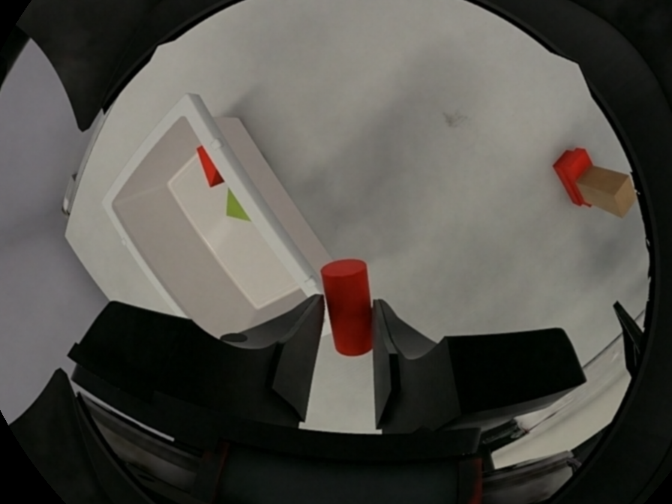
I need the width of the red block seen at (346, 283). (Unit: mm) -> 24 mm
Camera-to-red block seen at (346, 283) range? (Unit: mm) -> 131 mm
